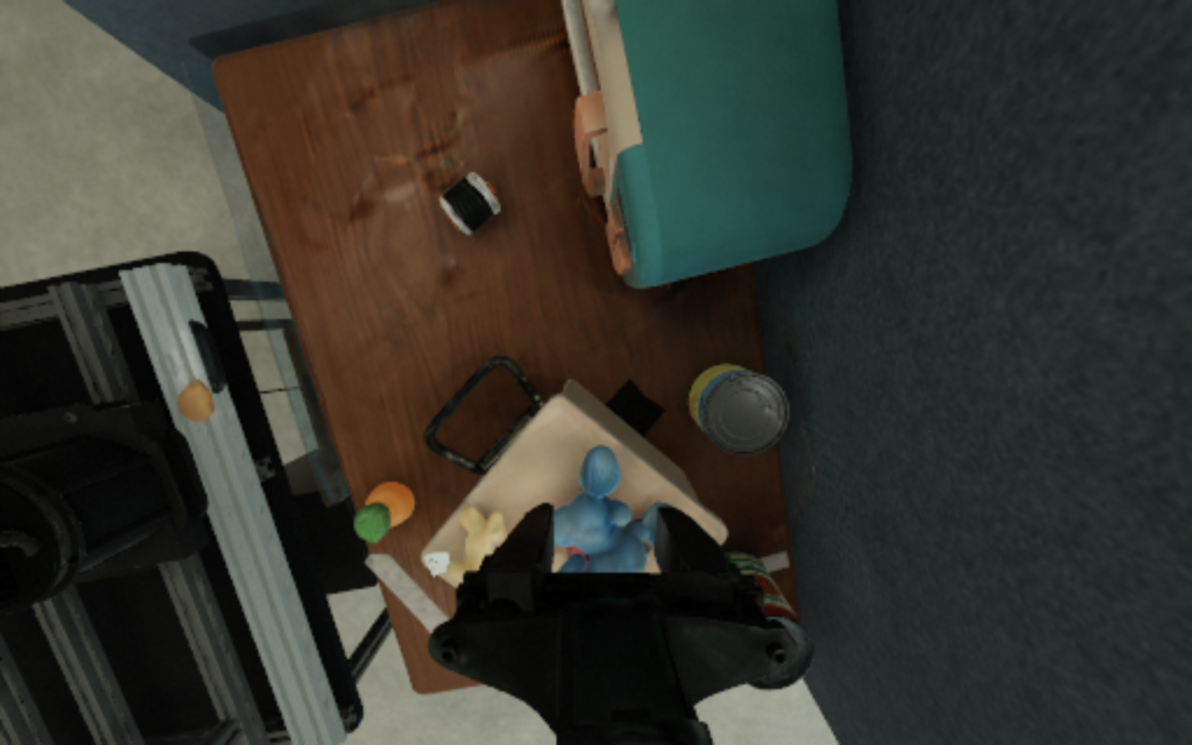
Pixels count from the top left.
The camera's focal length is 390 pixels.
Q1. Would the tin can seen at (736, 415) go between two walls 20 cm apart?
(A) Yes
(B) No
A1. A

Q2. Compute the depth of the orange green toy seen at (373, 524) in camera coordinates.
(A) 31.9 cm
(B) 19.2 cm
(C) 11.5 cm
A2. A

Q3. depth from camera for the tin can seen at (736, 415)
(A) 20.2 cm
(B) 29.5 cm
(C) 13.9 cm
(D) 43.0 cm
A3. B

